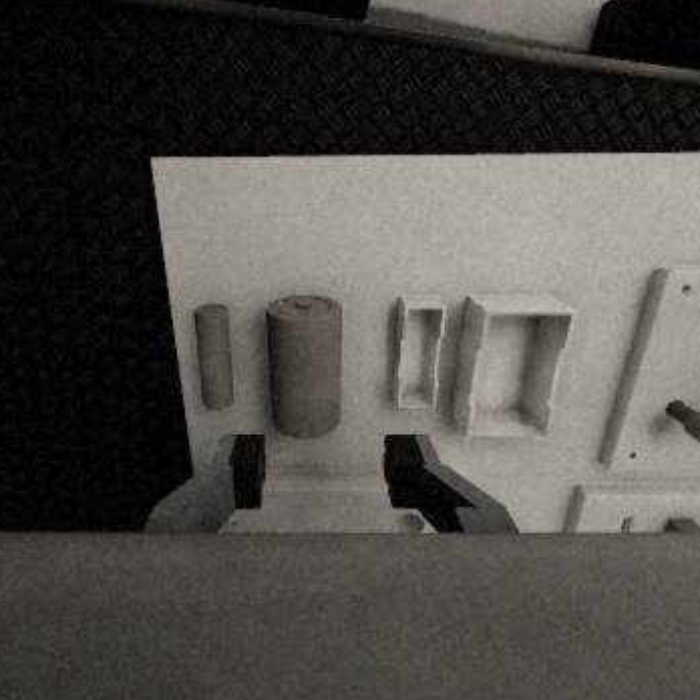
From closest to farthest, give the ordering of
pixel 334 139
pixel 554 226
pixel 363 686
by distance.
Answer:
1. pixel 363 686
2. pixel 334 139
3. pixel 554 226

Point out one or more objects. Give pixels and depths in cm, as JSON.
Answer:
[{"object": "narrow grey cylinder", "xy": [210, 326], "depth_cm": 16.2}, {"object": "thick grey cylinder", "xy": [298, 405], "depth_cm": 16.5}]

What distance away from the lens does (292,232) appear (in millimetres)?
161

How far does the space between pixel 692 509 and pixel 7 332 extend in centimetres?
38.1

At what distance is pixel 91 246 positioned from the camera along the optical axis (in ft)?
0.53

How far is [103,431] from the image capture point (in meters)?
0.21

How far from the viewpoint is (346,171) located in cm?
15.1

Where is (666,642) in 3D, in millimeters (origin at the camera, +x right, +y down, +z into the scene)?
(52, 47, 80)

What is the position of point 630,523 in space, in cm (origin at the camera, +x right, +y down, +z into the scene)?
(15.0, 8.7, 24.9)

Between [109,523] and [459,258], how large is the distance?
26.2cm

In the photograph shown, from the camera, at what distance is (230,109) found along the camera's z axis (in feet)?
0.46

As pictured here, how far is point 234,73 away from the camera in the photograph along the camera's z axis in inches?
5.28

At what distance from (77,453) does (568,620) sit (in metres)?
0.24

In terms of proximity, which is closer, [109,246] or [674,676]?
[674,676]

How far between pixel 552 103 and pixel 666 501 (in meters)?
0.22

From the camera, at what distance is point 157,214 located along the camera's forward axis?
0.16m

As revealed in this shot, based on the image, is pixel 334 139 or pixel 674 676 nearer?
pixel 674 676

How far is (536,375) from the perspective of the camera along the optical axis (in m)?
0.20
